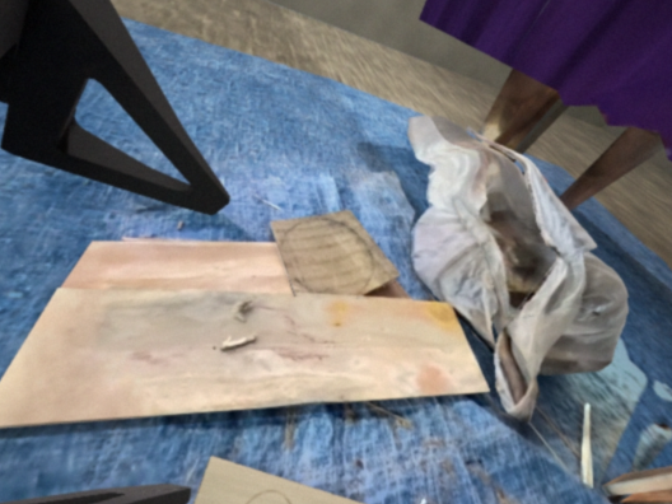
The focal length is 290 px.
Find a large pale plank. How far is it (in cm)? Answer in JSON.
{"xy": [73, 377], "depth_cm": 28.9}
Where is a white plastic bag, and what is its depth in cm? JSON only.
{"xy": [498, 229], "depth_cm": 48.7}
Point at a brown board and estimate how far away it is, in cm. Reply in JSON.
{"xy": [329, 245], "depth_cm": 52.1}
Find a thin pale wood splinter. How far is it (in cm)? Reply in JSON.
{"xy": [586, 480], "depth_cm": 39.7}
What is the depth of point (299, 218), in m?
0.539
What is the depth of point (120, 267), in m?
0.388
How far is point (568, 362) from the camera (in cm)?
42.8
